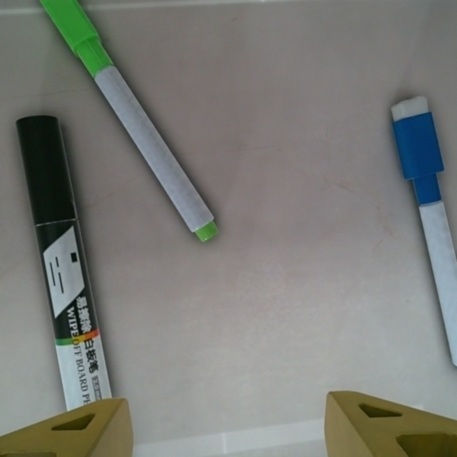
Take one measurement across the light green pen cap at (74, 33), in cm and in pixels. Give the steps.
Actual size ≈ 1.1 cm
Endpoints: (65, 40), (91, 23)
Size in the image = √((91 - 65)² + (40 - 23)²) = 31 px
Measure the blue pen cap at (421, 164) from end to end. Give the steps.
Actual size ≈ 4.2 cm
Endpoints: (407, 100), (430, 203)
Size in the image = √((430 - 407)² + (203 - 100)²) = 106 px
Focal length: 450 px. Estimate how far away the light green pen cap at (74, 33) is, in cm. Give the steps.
Distance from the camera = focal length × actual size / size in the image = 450 × 1.1 / 31 = 16.0 cm
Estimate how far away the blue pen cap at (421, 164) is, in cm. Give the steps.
Distance from the camera = focal length × actual size / size in the image = 450 × 4.2 / 106 = 17.8 cm
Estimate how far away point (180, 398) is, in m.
0.18
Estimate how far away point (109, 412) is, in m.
0.08
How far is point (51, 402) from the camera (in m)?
0.18
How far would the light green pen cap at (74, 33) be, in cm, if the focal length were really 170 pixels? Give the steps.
Distance from the camera = focal length × actual size / size in the image = 170 × 1.1 / 31 = 6.0 cm
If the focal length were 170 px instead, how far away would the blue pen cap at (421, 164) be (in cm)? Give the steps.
Distance from the camera = focal length × actual size / size in the image = 170 × 4.2 / 106 = 6.7 cm
